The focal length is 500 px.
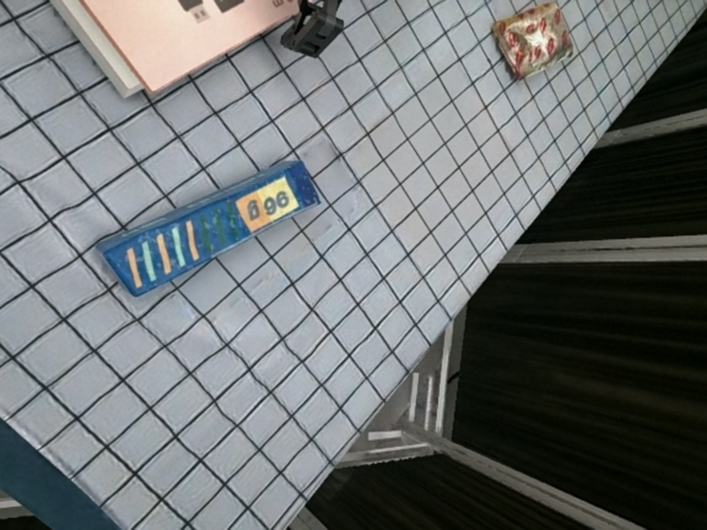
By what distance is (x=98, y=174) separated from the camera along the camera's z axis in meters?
0.47

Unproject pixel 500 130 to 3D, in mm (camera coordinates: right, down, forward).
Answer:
(211, -193, 714)

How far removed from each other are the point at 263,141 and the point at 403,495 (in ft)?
2.70

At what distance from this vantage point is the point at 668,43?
3.053ft

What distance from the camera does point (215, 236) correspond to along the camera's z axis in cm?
47.3

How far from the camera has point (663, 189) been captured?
1.09m

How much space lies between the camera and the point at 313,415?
0.57m

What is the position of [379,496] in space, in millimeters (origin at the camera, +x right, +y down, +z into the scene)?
(56, 479, 1037)

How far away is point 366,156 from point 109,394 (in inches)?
14.70

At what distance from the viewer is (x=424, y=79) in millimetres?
648

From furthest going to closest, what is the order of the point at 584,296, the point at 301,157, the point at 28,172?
1. the point at 584,296
2. the point at 301,157
3. the point at 28,172

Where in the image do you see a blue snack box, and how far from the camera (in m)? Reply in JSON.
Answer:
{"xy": [221, 221], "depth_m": 0.475}

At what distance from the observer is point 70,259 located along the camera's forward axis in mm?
454

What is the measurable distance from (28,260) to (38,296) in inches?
1.25

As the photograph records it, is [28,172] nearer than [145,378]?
Yes

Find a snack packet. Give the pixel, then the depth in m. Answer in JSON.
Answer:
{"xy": [543, 34], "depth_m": 0.721}

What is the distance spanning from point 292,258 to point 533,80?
0.47m

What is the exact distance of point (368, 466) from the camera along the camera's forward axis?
3.933 feet
